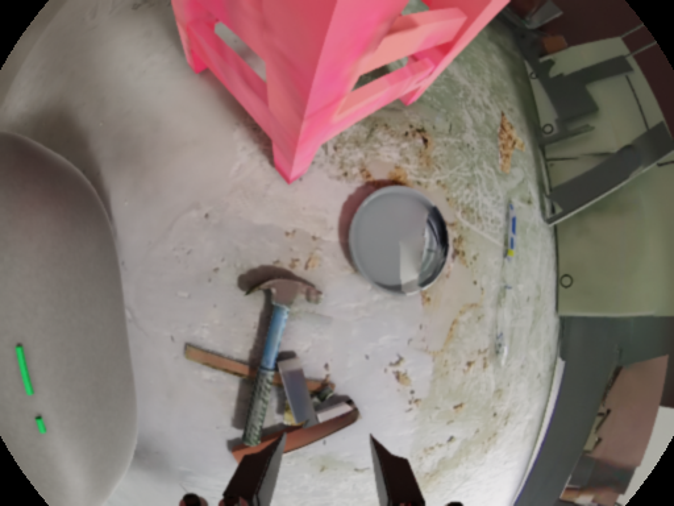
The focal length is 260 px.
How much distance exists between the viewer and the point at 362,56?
0.164 meters

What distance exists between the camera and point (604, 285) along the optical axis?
413 millimetres

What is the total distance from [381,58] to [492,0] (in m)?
0.168

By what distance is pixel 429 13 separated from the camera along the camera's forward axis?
18.4 centimetres

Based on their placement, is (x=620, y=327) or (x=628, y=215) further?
(x=620, y=327)

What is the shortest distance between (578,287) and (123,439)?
3.133ft

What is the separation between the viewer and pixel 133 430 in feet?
0.738

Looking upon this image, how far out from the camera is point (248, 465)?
0.249ft

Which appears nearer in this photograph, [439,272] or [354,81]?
[354,81]

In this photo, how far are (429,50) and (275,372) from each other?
21.14 inches

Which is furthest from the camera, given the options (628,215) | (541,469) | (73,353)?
(541,469)

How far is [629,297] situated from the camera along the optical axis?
344mm

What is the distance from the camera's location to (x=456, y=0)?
19.2cm

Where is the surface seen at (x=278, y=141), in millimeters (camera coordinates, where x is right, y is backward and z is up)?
(-70, -293, 134)

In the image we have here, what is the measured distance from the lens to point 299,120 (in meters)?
0.216

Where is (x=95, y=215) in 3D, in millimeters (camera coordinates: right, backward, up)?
(-291, -222, 45)

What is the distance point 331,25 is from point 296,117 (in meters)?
0.113
